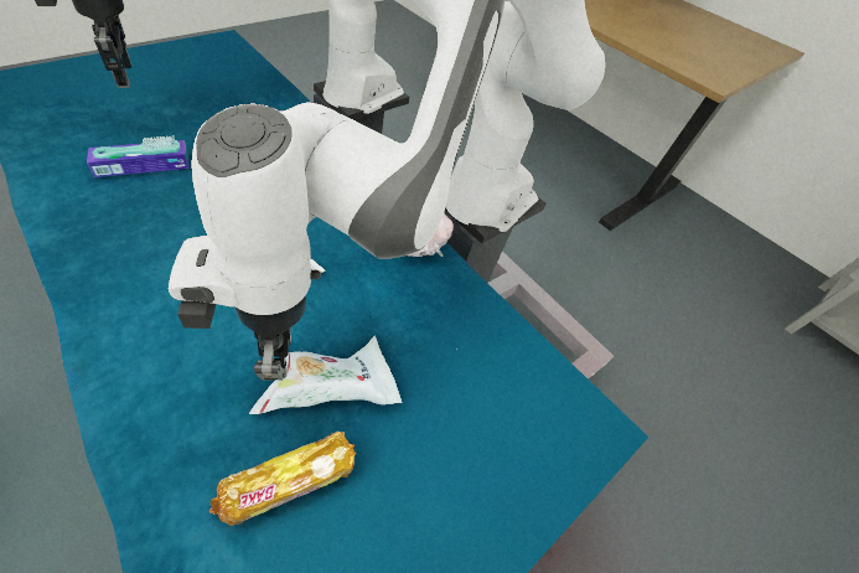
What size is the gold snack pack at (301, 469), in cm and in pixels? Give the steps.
Actual span ≈ 18.8 cm
Opposite edges: (209, 510), (353, 447)
Span in pixels = sqrt((353 - 209)^2 + (510 - 447)^2) = 157 px
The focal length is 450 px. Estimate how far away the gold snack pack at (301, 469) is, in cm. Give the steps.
Distance = focal length * actual span / span in pixels = 450 * 18.8 / 157 = 53.9 cm
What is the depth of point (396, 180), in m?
0.362
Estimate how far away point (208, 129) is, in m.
0.325
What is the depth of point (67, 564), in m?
1.096
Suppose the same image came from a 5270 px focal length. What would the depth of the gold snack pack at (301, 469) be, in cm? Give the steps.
Distance = focal length * actual span / span in pixels = 5270 * 18.8 / 157 = 631.1 cm
